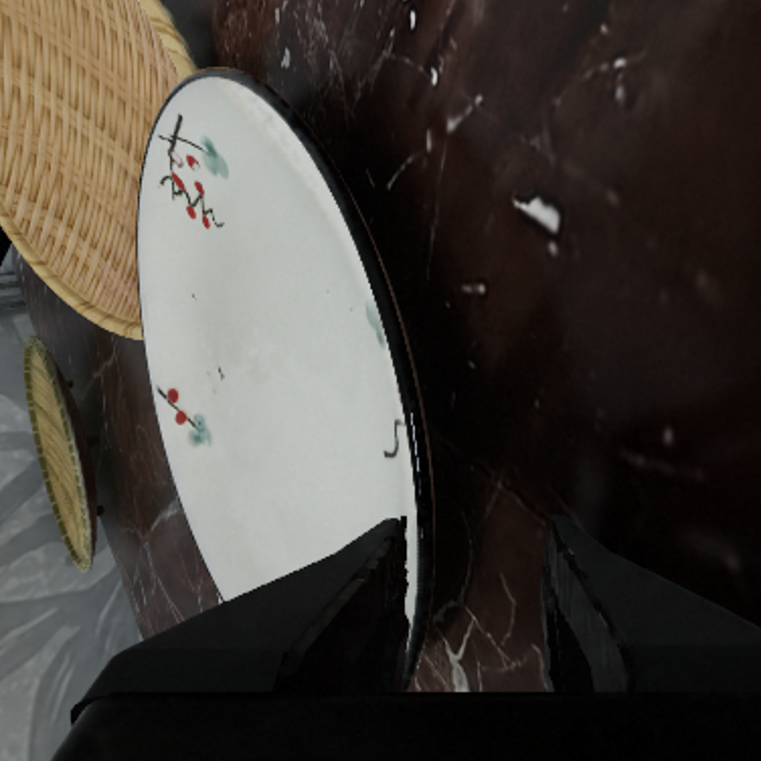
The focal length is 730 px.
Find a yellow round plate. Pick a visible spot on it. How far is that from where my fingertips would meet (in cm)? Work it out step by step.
Where the fingertips would meet: pixel (475, 550), depth: about 14.9 cm
Yellow round plate: pixel (45, 383), depth: about 57.9 cm
Forward = object depth - fingertip depth = 57.9 - 14.9 = 43.0 cm
Right of the fingertips: about -34.9 cm
Down from the fingertips: about 1.0 cm
Straight-line distance = sqrt(forward^2 + right^2 + down^2) = sqrt(43.0^2 + (-34.9)^2 + 1.0^2) = 55.4 cm
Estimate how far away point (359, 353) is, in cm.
19.2
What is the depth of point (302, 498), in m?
0.237
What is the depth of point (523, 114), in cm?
14.5
